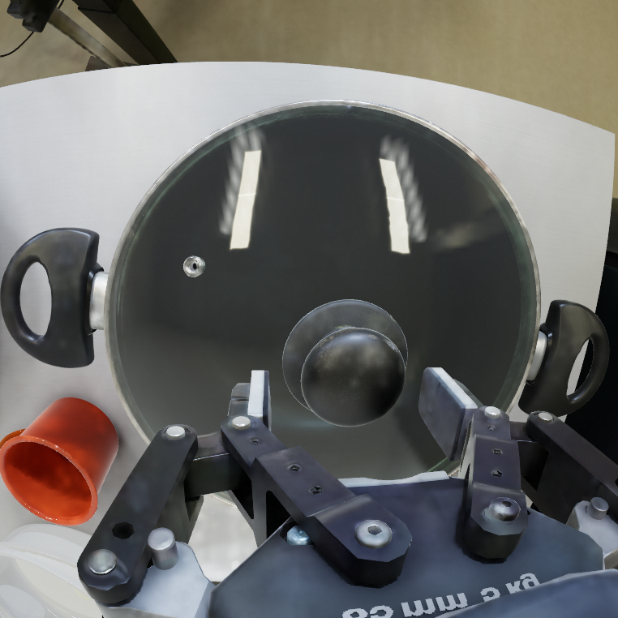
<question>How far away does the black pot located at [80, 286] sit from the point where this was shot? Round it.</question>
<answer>19 centimetres</answer>
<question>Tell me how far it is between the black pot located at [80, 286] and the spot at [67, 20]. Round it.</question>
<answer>32 centimetres</answer>
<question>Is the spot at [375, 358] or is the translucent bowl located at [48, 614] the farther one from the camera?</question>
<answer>the translucent bowl located at [48, 614]</answer>
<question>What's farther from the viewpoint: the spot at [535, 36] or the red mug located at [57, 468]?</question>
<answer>the spot at [535, 36]</answer>
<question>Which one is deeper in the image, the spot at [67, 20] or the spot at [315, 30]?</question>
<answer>the spot at [315, 30]</answer>
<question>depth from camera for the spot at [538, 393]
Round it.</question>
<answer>24 centimetres</answer>
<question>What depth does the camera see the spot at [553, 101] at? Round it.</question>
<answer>115 centimetres</answer>
